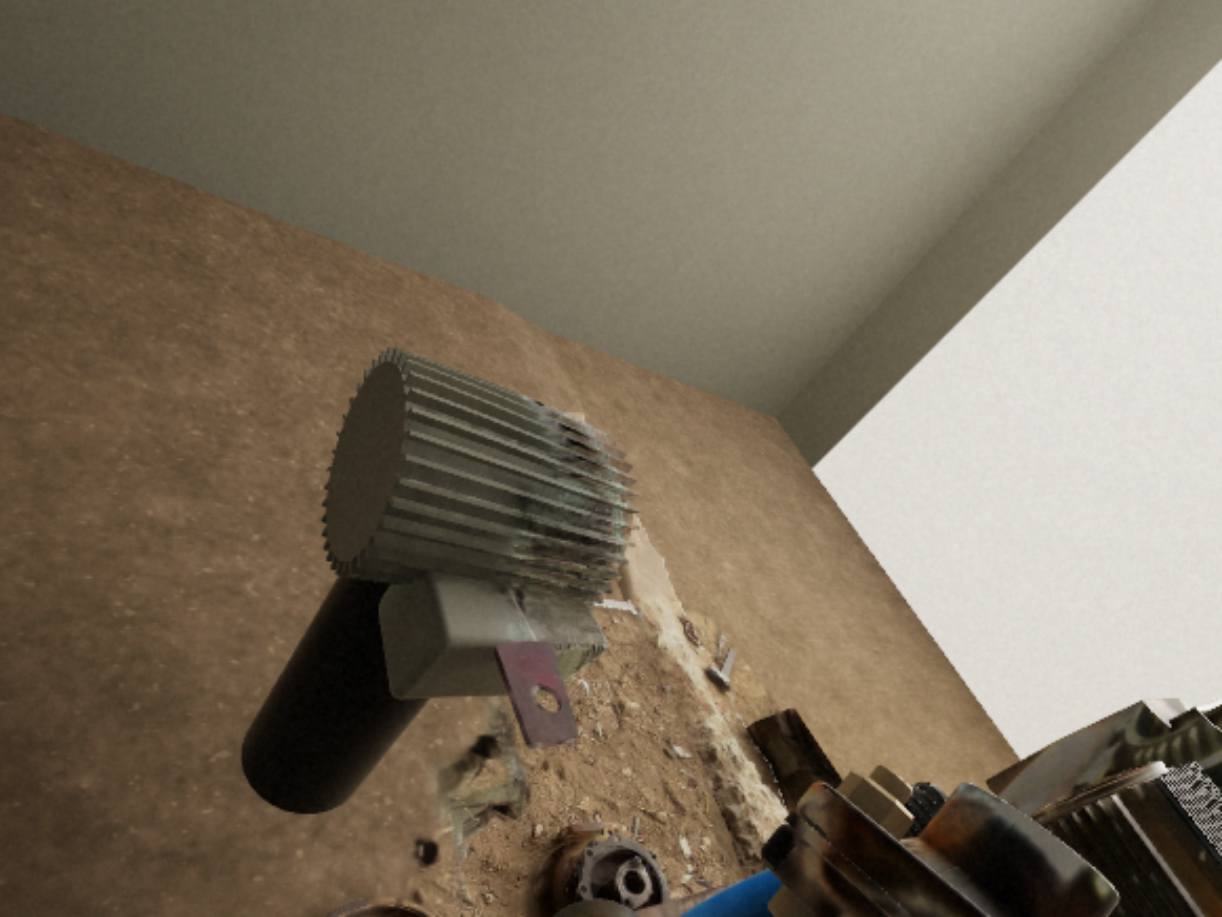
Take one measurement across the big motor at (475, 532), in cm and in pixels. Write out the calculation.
Actual span ≈ 35.3 cm
Edge pixels: (415, 697), (525, 397)
Span in the image = √((525 − 415)² + (697 − 397)²) = 320 px
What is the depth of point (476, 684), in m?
0.83
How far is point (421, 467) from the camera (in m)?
0.73
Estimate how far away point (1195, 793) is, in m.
0.50
